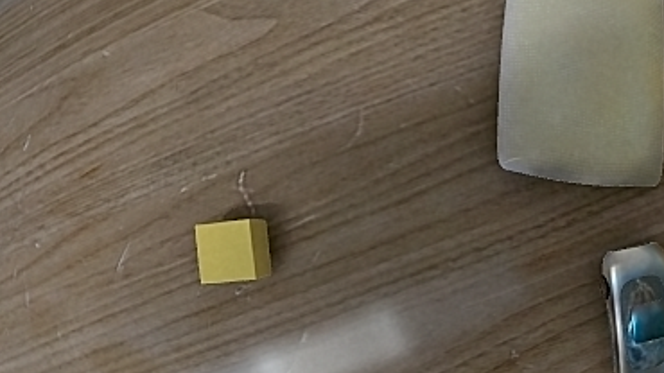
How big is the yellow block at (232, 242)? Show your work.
True span: about 2.5 cm
Edge pixels: (230, 220), (236, 281)
Span in the image = sqrt((236 - 230)^2 + (281 - 220)^2) = 61 px
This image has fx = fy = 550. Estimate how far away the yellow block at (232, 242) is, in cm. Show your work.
Distance from the camera = focal length * true span / span in the image = 550 * 2.5 / 61 = 22.5 cm
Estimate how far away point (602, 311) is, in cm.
23.0
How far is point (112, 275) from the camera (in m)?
0.24
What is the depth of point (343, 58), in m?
0.24
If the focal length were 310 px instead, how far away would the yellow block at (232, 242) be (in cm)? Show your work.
Distance from the camera = focal length * true span / span in the image = 310 * 2.5 / 61 = 12.7 cm
